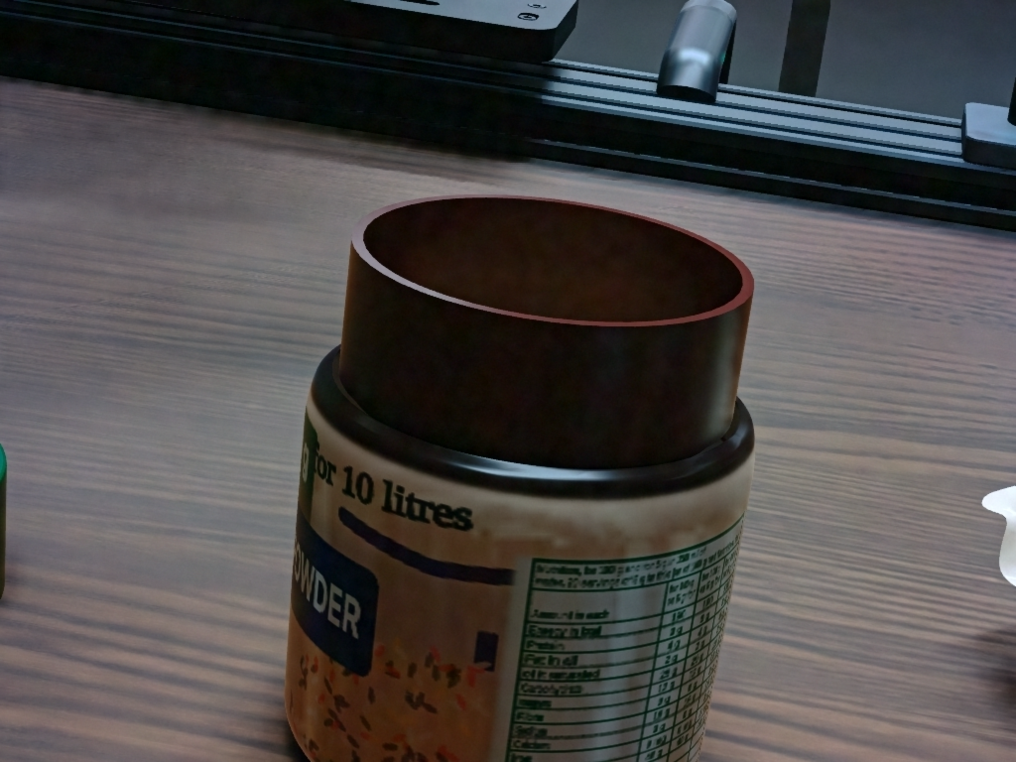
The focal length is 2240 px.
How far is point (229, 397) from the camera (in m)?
0.479
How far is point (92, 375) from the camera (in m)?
0.482
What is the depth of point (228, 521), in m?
0.421
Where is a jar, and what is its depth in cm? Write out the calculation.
Position in the image: (457, 577)
Edges: (300, 470), (747, 502)
Size in the image = sqrt((747 - 300)^2 + (502 - 470)^2) = 448 px
Real size: about 6.5 cm
Depth = focal length * real size / size in the image = 2240 * 6.5 / 448 = 32.5 cm
